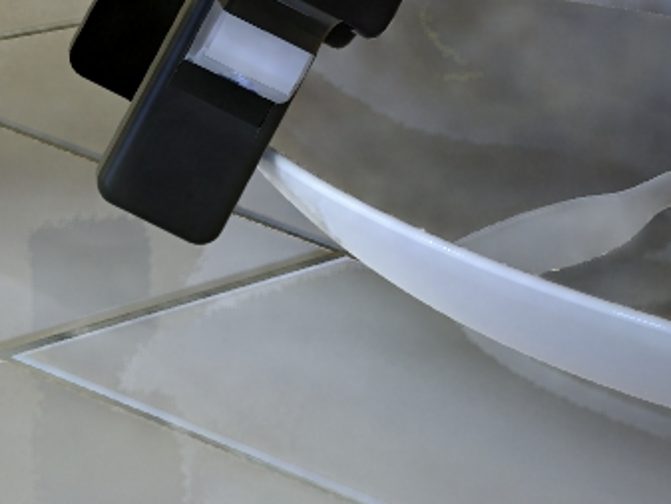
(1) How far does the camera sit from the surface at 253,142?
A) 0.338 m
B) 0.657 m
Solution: B
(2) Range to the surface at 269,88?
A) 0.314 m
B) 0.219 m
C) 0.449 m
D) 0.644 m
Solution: D
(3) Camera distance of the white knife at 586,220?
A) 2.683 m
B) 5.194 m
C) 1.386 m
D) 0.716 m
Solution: D
